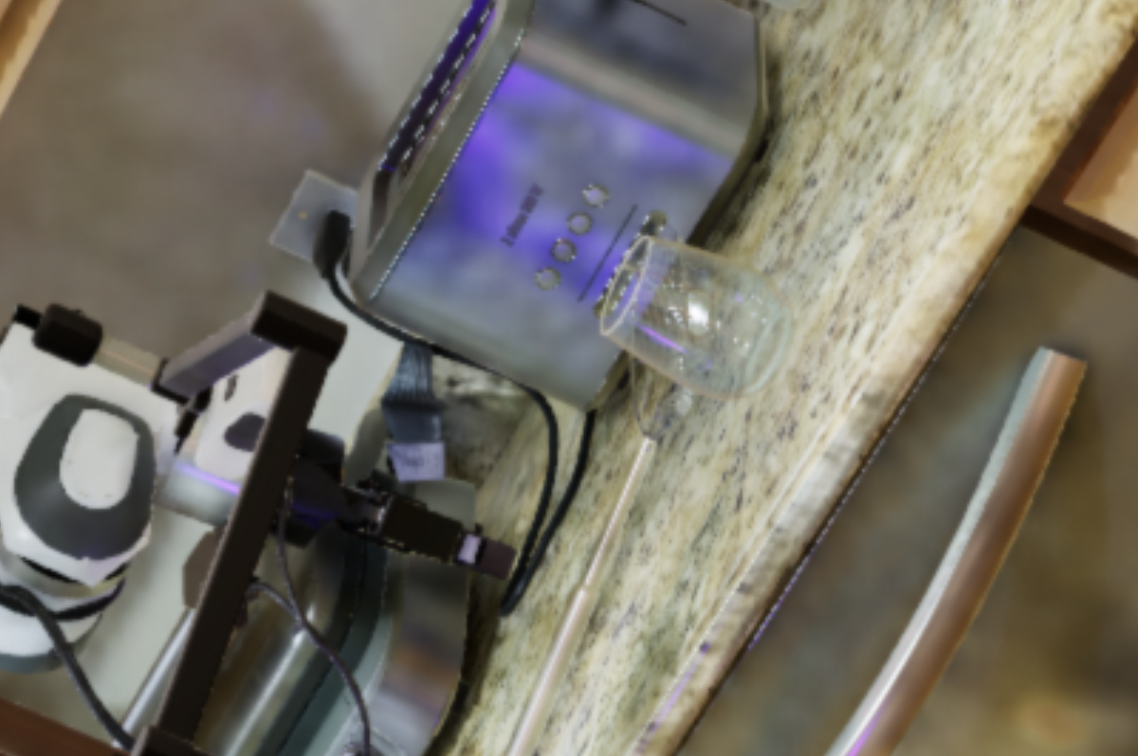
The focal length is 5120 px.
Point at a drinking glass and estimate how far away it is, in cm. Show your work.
Location: (741, 331)
Endpoints: (614, 275), (784, 360)
Size in the image = √((784 − 614)² + (360 − 275)²) = 190 px
Real size ≈ 12.1 cm
Distance = focal length × real size / size in the image = 5120 × 12.1 / 190 = 326.1 cm
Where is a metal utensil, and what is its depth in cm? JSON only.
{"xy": [559, 669], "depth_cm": 326.8}
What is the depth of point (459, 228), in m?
3.365
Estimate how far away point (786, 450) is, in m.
3.029
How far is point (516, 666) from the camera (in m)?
3.419
